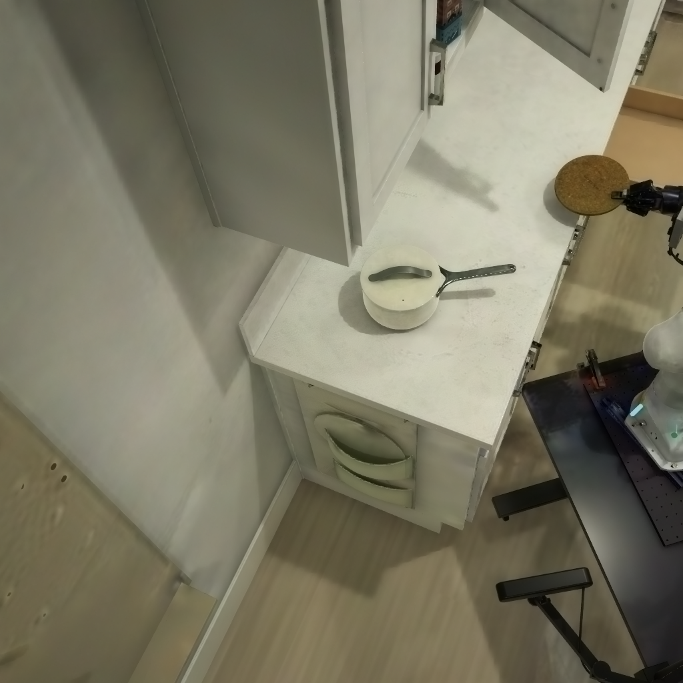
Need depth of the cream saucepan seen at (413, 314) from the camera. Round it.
1.9 meters
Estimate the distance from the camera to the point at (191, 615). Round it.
2.0 meters
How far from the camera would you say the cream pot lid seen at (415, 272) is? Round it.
1.9 meters
